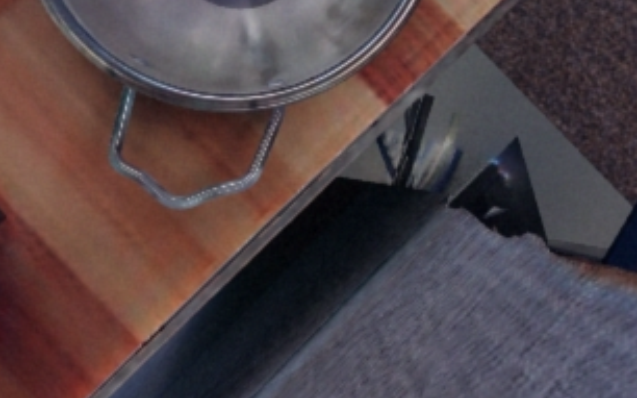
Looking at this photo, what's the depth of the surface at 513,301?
Approximately 13.0 cm.
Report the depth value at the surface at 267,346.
Approximately 27.1 cm.
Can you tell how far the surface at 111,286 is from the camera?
Approximately 20.1 cm.
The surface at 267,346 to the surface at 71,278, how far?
Approximately 8.9 cm.
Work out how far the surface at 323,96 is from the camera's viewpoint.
Approximately 20.3 cm.
